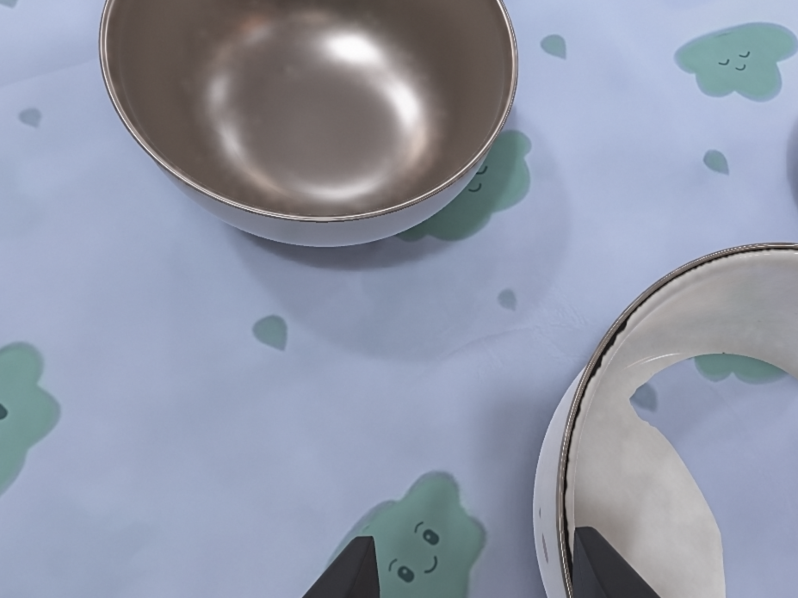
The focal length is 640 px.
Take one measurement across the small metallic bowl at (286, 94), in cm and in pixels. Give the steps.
Actual span ≈ 12.4 cm
Edges: (107, 94), (515, 94)
Span in pixels = 515 - 107 = 408 px
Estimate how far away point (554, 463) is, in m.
0.189
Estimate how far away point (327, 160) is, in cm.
24.9
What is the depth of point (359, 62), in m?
0.263
